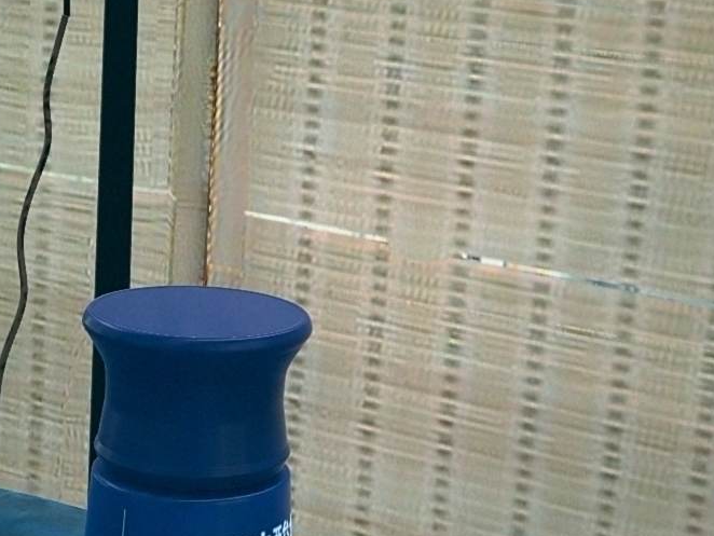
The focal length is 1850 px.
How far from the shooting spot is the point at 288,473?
0.409 m

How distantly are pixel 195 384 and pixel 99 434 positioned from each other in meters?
0.031

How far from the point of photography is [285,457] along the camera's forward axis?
1.320ft

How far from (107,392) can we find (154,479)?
0.077 feet

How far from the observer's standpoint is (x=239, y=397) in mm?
389

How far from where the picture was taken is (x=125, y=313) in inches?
15.58

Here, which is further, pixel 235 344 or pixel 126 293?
pixel 126 293

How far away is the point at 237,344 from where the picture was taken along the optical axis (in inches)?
14.96

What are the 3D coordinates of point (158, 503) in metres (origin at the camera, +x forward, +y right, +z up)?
(0.389, -0.042, -0.049)

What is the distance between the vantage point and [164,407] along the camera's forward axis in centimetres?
38.7

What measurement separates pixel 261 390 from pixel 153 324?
0.027m

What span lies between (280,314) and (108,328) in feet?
0.130

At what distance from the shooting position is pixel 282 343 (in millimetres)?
386

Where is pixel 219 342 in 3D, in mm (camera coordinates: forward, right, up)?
(379, -28, -15)

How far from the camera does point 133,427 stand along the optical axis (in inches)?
15.37

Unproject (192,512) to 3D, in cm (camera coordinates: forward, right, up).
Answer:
(38.8, -3.5, -5.1)

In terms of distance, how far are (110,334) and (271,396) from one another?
37 mm

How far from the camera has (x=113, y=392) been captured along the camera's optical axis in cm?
39.5

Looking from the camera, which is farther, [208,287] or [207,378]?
[208,287]

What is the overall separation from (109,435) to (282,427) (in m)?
0.037

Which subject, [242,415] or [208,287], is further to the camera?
[208,287]
